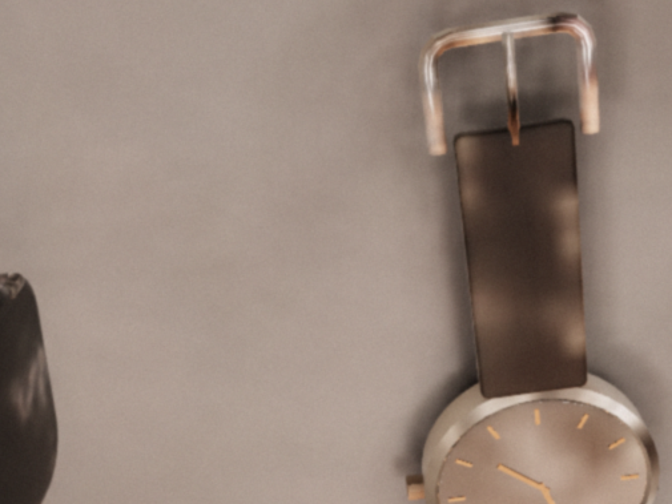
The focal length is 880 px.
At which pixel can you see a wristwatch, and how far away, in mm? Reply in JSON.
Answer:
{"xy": [518, 500], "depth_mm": 130}

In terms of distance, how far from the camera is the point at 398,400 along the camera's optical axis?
0.436ft

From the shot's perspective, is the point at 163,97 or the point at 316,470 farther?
the point at 316,470

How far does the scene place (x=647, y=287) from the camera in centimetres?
12.4

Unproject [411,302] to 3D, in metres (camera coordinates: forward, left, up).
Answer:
(0.126, -0.011, -0.007)

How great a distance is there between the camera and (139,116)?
0.114 meters

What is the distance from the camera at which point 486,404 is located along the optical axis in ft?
0.405

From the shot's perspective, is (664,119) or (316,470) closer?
(664,119)

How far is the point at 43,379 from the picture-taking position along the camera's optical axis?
2.46 inches

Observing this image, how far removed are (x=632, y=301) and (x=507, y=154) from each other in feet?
0.111

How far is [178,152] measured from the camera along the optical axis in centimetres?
11.6

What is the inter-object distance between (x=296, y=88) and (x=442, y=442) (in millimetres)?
54

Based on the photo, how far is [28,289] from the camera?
6.0 cm

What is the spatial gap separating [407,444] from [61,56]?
0.076 metres

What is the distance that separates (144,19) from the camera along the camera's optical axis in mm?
109

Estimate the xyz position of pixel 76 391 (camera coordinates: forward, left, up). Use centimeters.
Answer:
(13.2, 3.9, -2.1)

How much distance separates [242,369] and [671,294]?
0.063 metres
